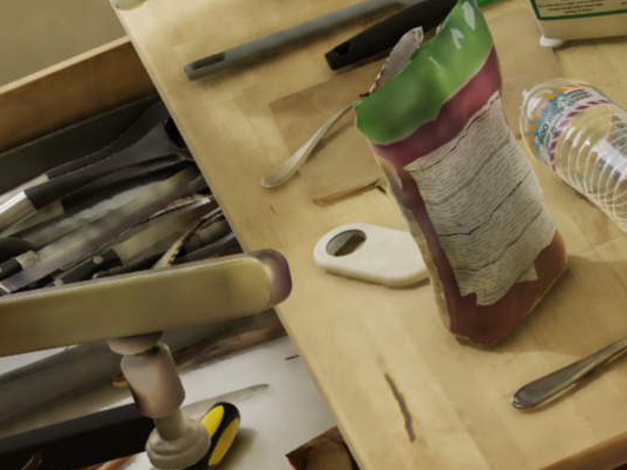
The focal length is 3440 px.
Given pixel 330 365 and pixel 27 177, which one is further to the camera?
pixel 27 177

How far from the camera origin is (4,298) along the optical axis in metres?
1.86

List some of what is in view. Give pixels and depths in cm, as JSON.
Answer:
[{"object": "green topped bag", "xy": [503, 251], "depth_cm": 225.3}]

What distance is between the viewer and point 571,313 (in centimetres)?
228.4

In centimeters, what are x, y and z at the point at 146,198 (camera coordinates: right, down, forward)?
(-14.1, -3.1, 289.7)

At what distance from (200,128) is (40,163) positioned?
388mm

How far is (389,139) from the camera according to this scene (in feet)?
7.18

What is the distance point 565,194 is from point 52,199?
0.63 m

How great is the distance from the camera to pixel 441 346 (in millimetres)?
2295

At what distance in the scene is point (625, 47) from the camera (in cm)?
253.5

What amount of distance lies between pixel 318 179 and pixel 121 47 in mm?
505

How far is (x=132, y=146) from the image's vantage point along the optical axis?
290.3 centimetres

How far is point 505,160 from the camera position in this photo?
2253 millimetres

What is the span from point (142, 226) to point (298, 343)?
550 millimetres

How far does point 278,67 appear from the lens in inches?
104.66

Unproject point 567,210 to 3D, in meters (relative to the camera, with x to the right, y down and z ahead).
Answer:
(0.175, -0.017, 2.384)
